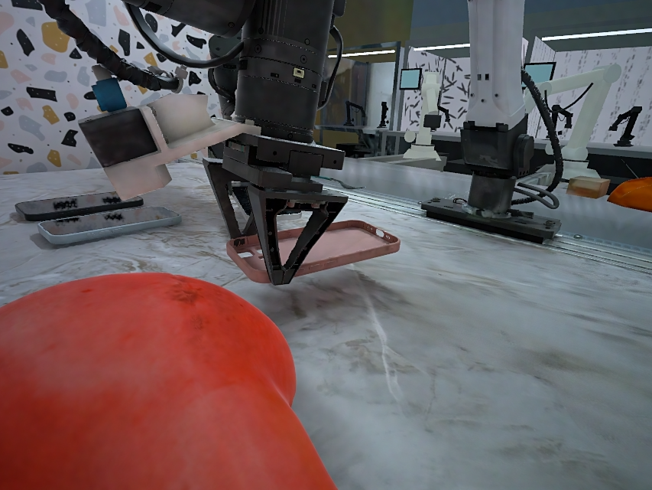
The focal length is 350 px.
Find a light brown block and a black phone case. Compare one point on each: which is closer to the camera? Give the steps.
Light brown block: pixel (591, 184), depth ≈ 79.9 cm
Black phone case: pixel (134, 204), depth ≈ 54.9 cm
Comparison: 54.9 < 79.9
Answer: black phone case
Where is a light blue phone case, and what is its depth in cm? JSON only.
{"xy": [87, 235], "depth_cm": 40.0}
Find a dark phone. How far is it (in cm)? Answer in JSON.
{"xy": [61, 229], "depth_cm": 40.3}
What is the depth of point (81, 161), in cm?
89.5
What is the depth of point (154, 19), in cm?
95.4
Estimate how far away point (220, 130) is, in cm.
21.0
